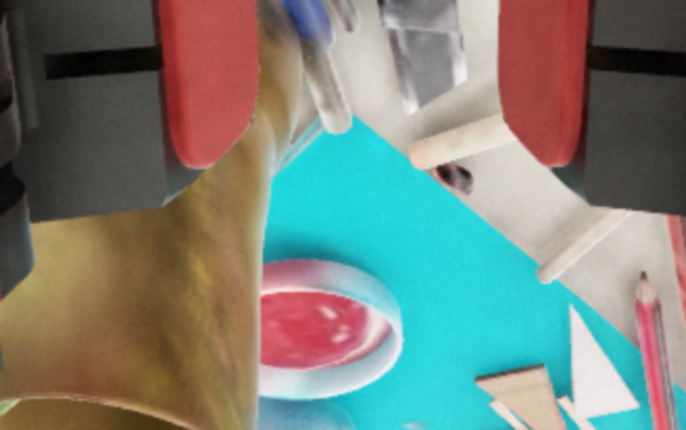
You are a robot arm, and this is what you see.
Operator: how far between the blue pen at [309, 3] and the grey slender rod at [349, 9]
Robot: 0.010 m
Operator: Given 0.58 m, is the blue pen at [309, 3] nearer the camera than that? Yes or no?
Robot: yes
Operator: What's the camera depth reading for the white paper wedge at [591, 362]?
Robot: 0.338 m
